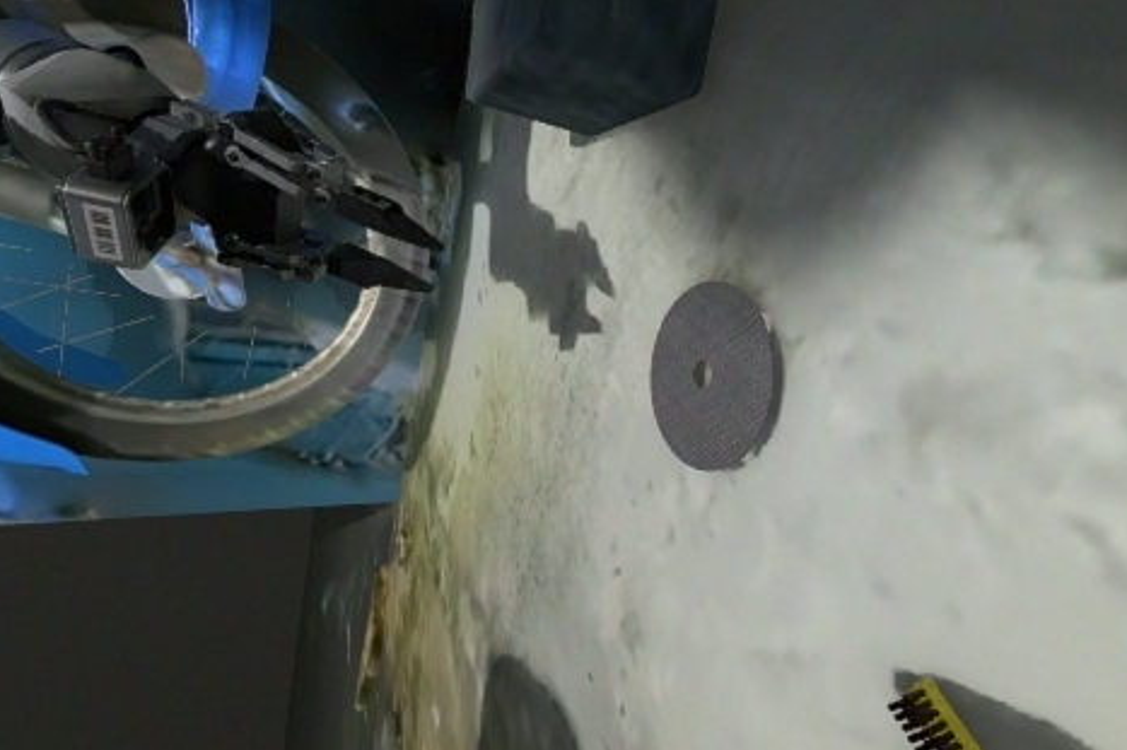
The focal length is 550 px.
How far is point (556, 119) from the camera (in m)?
0.44
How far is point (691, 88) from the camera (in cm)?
34.2
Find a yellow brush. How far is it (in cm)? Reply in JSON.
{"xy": [937, 717], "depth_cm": 18.6}
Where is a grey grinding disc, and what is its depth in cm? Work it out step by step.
Pixel: (732, 353)
Edge pixels: (711, 280), (711, 472)
Apparent size = 472 - 280 = 192 px
Actual size ~ 10.5 cm
Distance from the camera = focal length * actual size / apparent size = 550 * 10.5 / 192 = 30.1 cm
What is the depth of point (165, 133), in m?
0.28
